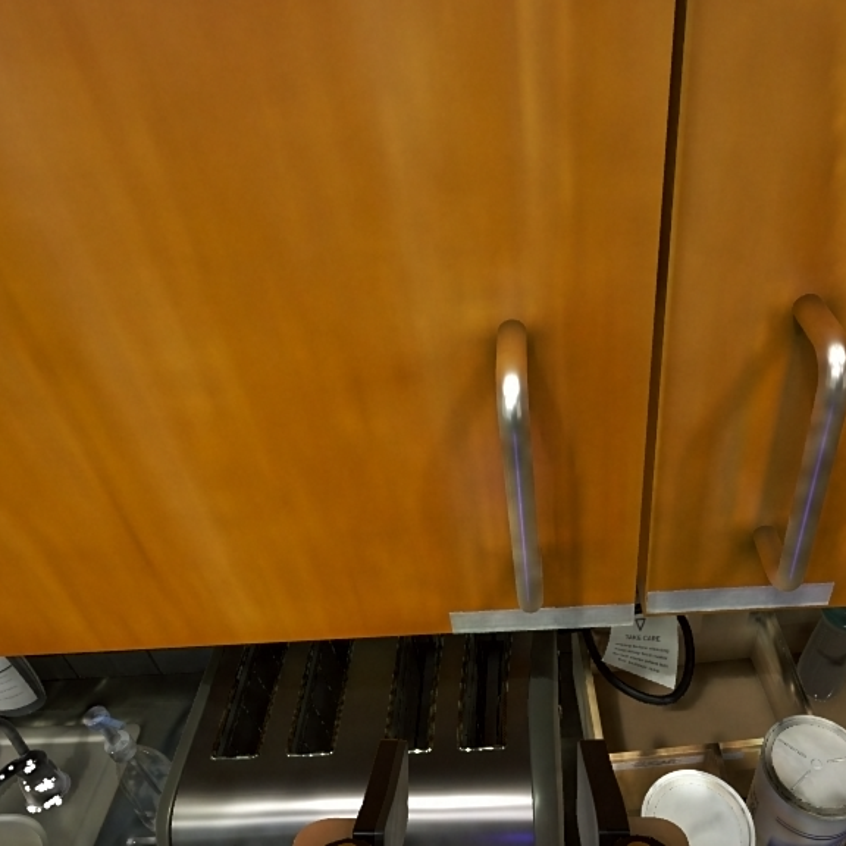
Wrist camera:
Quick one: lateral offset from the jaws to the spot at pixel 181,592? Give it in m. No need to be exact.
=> 0.13 left
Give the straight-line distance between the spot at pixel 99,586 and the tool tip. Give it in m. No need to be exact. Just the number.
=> 0.19
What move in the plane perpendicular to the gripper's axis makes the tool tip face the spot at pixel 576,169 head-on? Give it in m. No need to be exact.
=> 0.02 right, then 0.15 up
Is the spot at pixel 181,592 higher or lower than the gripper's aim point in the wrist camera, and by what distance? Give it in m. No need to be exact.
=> 0.01 up
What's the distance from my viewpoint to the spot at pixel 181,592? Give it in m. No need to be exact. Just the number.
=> 0.29
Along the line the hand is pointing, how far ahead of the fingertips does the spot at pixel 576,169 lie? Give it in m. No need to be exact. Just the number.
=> 0.02
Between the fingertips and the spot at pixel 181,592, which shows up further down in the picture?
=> the fingertips
